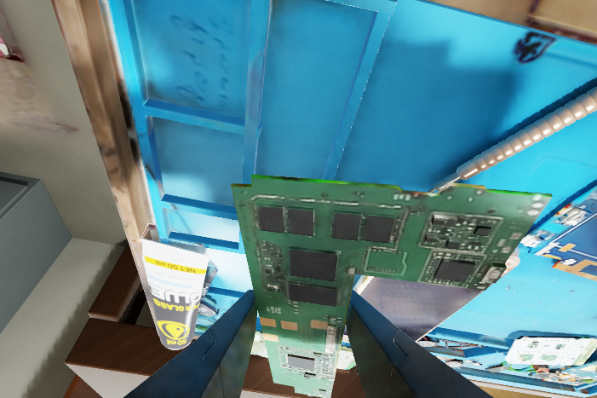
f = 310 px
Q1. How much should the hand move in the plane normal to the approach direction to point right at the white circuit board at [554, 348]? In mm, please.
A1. 218 millimeters right; 127 millimeters down.

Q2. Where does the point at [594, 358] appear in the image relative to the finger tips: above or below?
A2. Below.

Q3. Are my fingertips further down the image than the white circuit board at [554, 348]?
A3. No.

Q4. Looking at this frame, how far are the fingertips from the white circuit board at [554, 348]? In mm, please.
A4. 261 millimeters.

